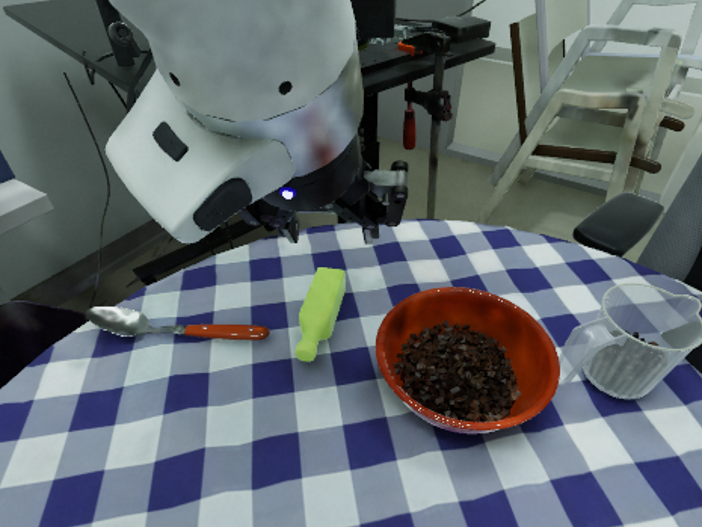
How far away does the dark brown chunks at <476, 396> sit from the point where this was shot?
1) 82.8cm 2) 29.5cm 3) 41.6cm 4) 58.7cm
3
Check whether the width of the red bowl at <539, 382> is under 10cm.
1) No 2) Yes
1
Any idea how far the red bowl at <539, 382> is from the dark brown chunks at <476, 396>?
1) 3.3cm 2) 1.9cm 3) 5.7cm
3
